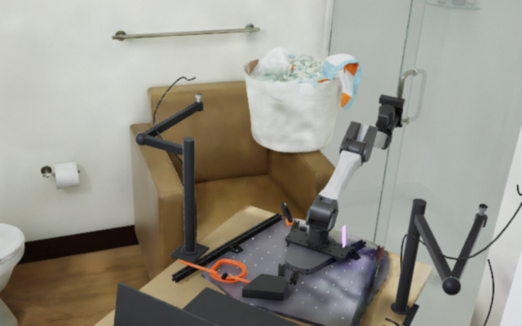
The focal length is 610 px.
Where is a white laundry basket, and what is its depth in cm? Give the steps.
Pixel: (309, 119)
Edges: (248, 102), (335, 117)
Span in the image = sqrt((335 - 248)^2 + (117 - 102)^2) = 88 px
Actual span ≈ 39.0 cm
Depth = focal length * actual span / span in the image = 610 * 39.0 / 88 = 270.3 cm
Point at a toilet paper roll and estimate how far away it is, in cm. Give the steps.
Pixel: (65, 176)
Edges: (64, 163), (68, 187)
Span in the image = sqrt((68 - 64)^2 + (187 - 163)^2) = 24 px
Actual span ≈ 11.4 cm
Depth = focal length * actual span / span in the image = 610 * 11.4 / 24 = 289.8 cm
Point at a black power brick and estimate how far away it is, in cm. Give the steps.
Pixel: (272, 283)
Edges: (246, 284), (288, 288)
Span in the image = sqrt((288 - 246)^2 + (288 - 284)^2) = 42 px
Actual span ≈ 12.0 cm
Depth = focal length * actual span / span in the image = 610 * 12.0 / 42 = 174.3 cm
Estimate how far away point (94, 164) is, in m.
2.99
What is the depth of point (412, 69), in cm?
238.4
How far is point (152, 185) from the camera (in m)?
2.44
